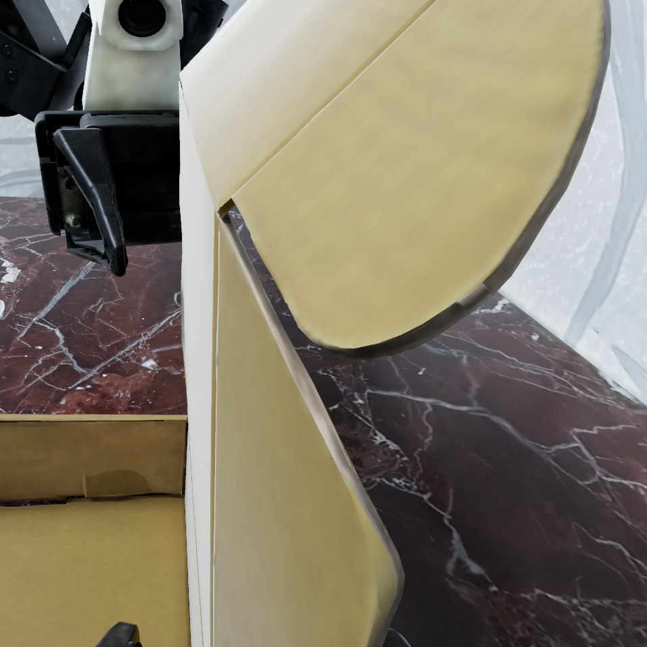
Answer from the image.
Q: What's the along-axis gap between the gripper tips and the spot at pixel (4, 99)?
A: 299 mm
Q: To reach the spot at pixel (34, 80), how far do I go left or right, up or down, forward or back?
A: Left by 133 mm, then up by 90 mm, then forward by 299 mm
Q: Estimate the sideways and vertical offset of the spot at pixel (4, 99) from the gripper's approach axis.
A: Left by 152 mm, then up by 80 mm
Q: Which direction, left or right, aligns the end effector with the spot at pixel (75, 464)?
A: Left
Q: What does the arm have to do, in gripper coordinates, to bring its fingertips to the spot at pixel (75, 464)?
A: Left by 89 mm, then down by 80 mm, then forward by 164 mm
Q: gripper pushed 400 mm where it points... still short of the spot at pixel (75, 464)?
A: No
